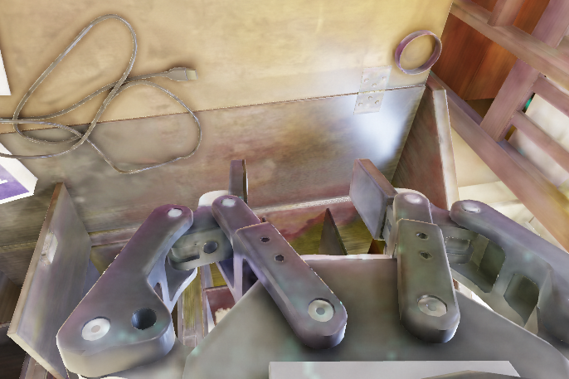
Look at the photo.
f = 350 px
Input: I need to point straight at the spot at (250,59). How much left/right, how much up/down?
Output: 0.5 inches to the left; 0.4 inches up
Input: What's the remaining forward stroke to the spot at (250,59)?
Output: 11.8 inches
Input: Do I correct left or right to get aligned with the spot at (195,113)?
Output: left
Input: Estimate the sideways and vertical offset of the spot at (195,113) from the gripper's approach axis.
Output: 3.4 inches to the left; 2.3 inches down
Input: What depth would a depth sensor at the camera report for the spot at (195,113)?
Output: 18.7 inches
